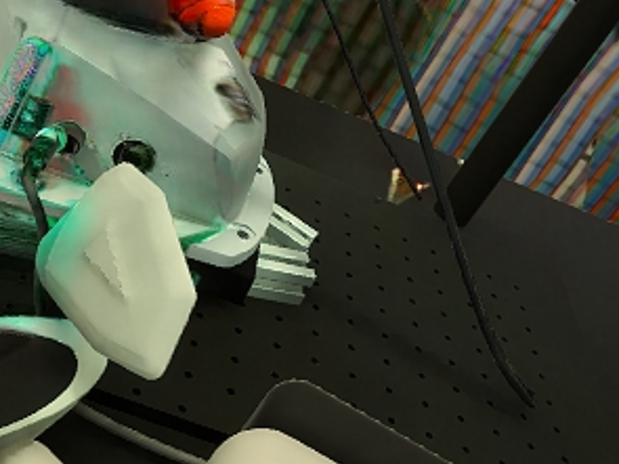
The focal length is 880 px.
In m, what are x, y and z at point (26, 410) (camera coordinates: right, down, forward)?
(-0.123, 0.077, 0.368)

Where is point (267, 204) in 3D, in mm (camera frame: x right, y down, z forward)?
(-28, -17, 563)

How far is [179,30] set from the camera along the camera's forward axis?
456mm

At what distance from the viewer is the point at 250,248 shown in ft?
1.71

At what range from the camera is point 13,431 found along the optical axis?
0.35 m

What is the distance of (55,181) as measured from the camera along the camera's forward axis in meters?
0.48

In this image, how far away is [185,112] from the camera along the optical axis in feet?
1.54

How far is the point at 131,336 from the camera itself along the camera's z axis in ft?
1.20

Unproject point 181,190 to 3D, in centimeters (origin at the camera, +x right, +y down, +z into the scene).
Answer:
(-7.4, -2.4, 49.7)

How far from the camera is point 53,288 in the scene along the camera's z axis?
1.276 feet

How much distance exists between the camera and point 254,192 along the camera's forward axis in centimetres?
56.7

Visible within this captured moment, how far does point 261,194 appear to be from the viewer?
1.868 ft
